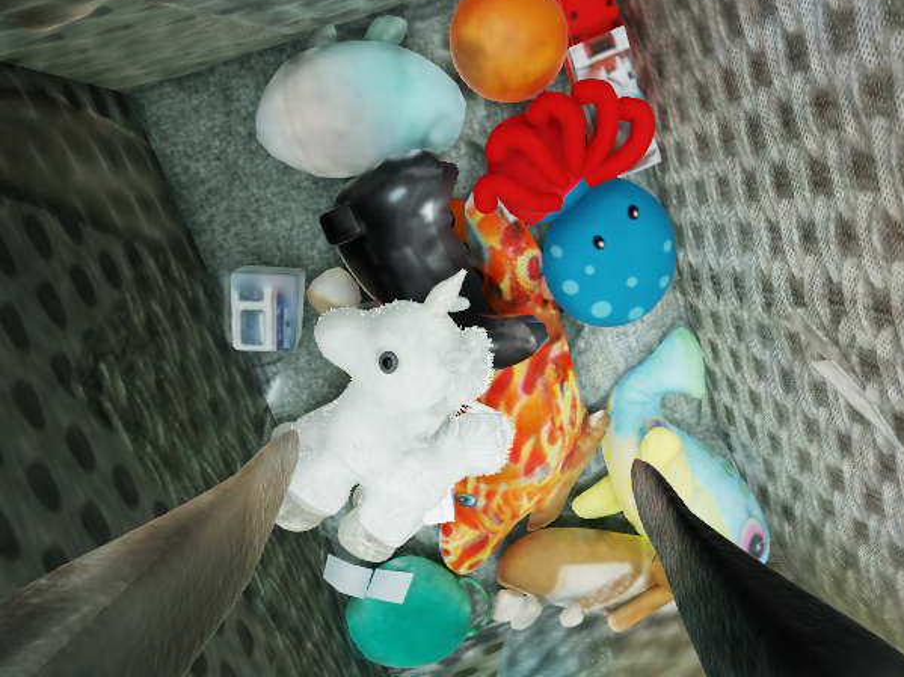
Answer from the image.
Quick one: fingertip distance to the green plush toy at 394,620? -> 329 millimeters
Relative to the hand, does the white stuffed toy unicorn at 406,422 fall on the left or right? -> left
if the hand moves 100 millimeters straight ahead, does it still fall short of the small box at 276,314 -> yes
right shift needed to reach the plush toy at 317,110? -> no
Which side would I find the small box on relative to my fingers, left or right? -> left
